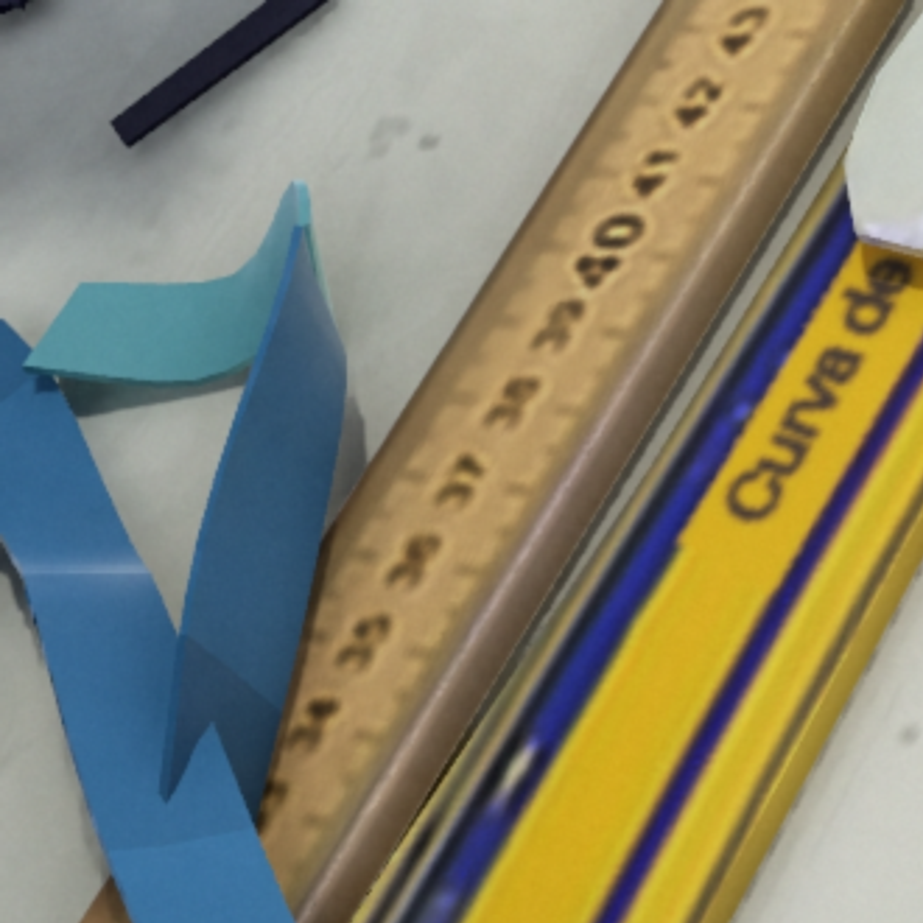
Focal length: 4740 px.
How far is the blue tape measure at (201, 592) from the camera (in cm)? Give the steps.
Physical size ≈ 2.8 cm
Endpoints: (25, 592), (310, 592)
Apparent size = 310 - 25 = 285 px
Distance = focal length × physical size / apparent size = 4740 × 2.8 / 285 = 46.6 cm
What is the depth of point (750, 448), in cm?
46.5
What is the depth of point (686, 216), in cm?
48.8
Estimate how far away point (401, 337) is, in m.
0.509
